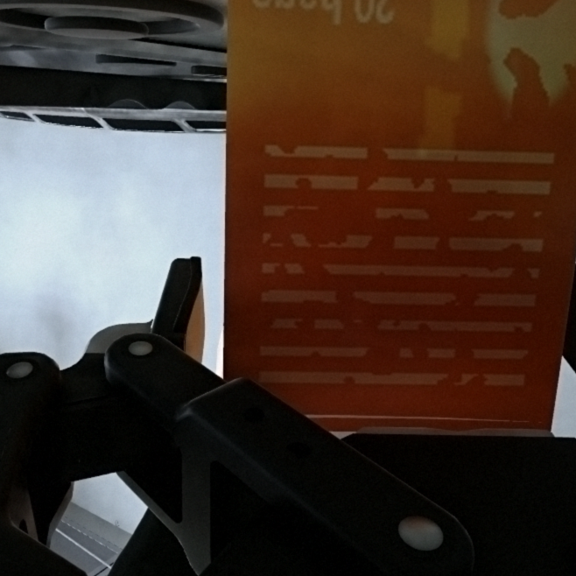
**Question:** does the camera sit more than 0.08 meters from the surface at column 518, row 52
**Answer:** Yes.

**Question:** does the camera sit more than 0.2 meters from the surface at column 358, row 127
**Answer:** No.

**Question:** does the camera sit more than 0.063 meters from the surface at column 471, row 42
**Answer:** Yes.

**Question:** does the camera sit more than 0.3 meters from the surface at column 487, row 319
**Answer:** No.

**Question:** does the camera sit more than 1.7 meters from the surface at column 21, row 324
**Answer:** No.

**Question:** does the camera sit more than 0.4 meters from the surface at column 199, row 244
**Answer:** Yes.

